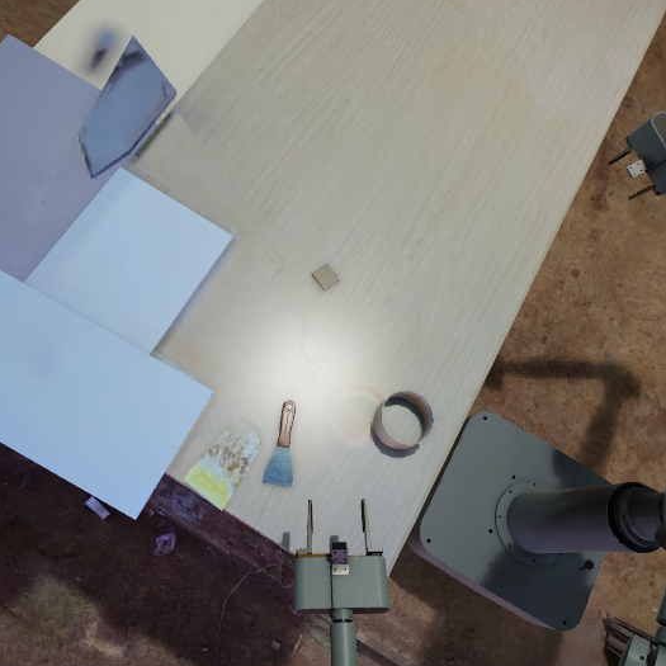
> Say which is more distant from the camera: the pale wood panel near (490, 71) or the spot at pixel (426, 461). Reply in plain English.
Comparing how far the pale wood panel near (490, 71) and the spot at pixel (426, 461) are from the camera, the farther is the pale wood panel near (490, 71).
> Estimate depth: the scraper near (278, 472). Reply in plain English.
The camera is separated from the scraper near (278, 472) by 4.2 ft.
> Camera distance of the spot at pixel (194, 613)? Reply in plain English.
Along the camera's viewing axis, the spot at pixel (194, 613) is 7.0 ft out.
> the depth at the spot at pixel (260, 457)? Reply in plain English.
The distance from the camera to the spot at pixel (260, 457) is 4.3 ft.
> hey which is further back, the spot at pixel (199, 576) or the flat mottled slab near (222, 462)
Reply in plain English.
Of the spot at pixel (199, 576) and the flat mottled slab near (222, 462), the camera is farther from the spot at pixel (199, 576).
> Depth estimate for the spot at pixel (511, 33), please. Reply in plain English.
Measured from the camera, the spot at pixel (511, 33) is 5.9 ft away.
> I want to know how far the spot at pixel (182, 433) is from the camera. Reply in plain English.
The image puts the spot at pixel (182, 433) at a depth of 4.1 ft.
